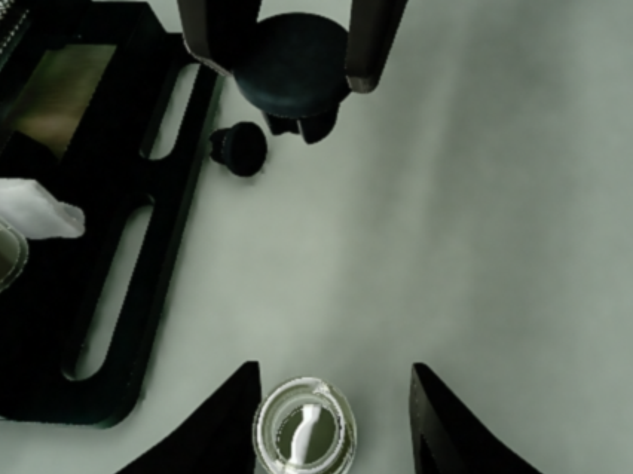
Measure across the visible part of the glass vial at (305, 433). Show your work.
Actual size ≈ 2.0 cm
Edges: (252, 433), (356, 433)
Size in pixels = 356 − 252 = 104 px
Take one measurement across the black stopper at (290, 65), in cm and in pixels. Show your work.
Actual size ≈ 1.9 cm
Edges: (288, 11), (294, 135)
Size in pixels = √((294 − 288)² + (135 − 11)²) = 124 px
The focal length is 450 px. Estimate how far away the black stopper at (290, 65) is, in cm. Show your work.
Depth = focal length × actual size ÷ size in pixels = 450 × 1.9 ÷ 124 = 6.9 cm
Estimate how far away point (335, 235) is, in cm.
14.7
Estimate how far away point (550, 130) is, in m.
0.169
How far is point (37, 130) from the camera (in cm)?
13.9
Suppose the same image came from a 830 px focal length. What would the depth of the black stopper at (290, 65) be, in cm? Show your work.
Depth = focal length × actual size ÷ size in pixels = 830 × 1.9 ÷ 124 = 12.7 cm
